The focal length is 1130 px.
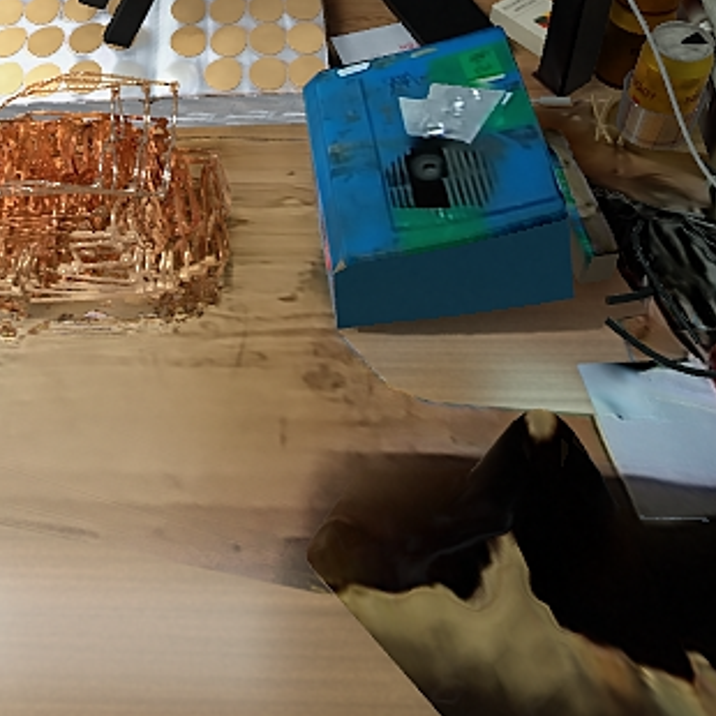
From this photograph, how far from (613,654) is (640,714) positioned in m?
0.042

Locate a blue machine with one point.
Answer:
(493, 213)

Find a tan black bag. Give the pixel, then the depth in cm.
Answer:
(527,613), 81.1 cm

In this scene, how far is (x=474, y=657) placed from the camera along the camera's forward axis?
2.615 ft

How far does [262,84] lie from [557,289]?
1.162ft

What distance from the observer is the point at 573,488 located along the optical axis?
829 millimetres

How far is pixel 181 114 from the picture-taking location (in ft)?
3.602

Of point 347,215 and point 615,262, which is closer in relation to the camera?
point 347,215

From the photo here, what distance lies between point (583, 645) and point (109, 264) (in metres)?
0.477

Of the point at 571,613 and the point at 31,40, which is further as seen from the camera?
the point at 31,40

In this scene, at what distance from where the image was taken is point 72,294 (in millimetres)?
936

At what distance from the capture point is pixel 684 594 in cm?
84.5

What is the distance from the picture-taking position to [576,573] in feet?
2.763

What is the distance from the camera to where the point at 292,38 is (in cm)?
112.4

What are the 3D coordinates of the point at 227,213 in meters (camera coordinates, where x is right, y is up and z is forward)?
(-0.121, 0.134, 1.033)

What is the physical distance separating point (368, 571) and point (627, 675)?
187mm

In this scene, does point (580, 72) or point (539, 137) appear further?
point (580, 72)

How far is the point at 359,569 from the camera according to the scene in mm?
836

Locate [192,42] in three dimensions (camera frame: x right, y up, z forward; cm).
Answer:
(-16.5, 31.7, 111.2)
